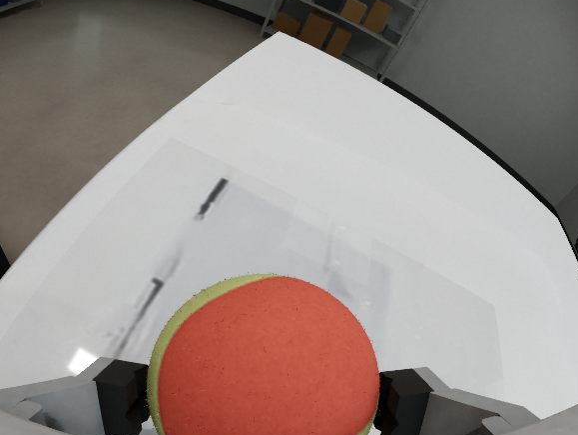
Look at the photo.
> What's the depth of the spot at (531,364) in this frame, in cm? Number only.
25.9
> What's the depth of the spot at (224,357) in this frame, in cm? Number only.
6.1
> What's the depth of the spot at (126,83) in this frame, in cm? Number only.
154.0
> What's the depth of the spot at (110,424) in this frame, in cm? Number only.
6.2
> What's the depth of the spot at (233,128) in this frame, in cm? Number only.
28.9
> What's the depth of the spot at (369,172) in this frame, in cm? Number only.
33.7
